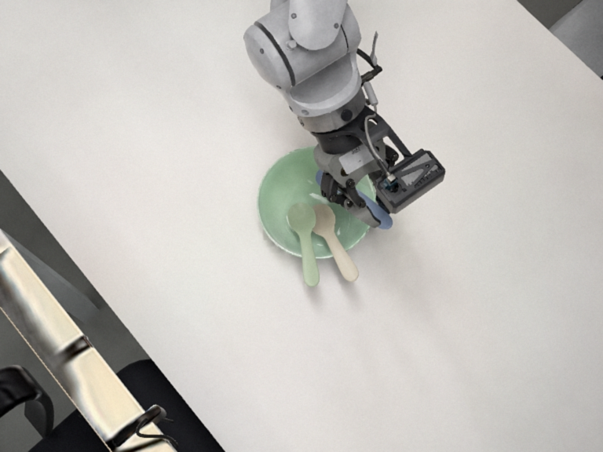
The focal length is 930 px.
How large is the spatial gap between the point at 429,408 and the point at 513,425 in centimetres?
10.5

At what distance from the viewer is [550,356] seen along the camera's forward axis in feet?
3.913

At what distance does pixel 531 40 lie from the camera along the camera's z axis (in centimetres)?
132.4

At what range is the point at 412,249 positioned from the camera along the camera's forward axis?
48.82 inches

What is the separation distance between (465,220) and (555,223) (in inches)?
4.67

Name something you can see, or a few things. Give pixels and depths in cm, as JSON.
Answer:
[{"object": "light green spoon", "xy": [305, 225], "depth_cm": 122.8}, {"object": "cream spoon", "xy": [325, 212], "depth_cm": 124.4}]

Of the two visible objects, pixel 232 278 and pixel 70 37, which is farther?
pixel 70 37

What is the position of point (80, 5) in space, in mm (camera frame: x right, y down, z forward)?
(-323, -322, 1363)

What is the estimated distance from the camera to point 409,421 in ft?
3.853

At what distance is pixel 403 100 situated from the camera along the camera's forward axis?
51.31 inches

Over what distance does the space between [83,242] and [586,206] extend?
677mm

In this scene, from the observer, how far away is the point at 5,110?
4.326 ft

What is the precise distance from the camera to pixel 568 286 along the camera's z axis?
1219 mm

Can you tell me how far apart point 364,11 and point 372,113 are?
16.35 inches

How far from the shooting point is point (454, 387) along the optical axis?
118.5 centimetres

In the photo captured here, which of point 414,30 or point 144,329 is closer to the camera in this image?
point 144,329

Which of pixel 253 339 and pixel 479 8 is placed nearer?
pixel 253 339

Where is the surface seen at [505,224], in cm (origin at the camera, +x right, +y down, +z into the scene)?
(27.2, -0.2, 124.6)
